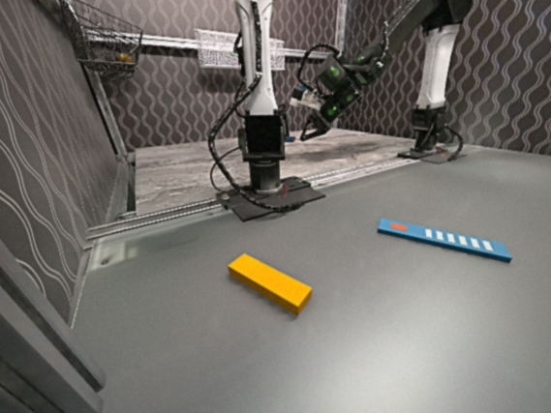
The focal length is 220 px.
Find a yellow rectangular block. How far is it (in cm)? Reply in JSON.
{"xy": [290, 300], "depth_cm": 20.3}
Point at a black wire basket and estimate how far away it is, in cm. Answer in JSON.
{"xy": [88, 61], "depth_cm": 53.3}
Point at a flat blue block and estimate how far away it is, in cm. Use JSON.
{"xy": [441, 238], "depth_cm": 29.6}
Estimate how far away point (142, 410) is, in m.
0.14
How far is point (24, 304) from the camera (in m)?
0.12
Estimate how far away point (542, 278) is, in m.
0.24
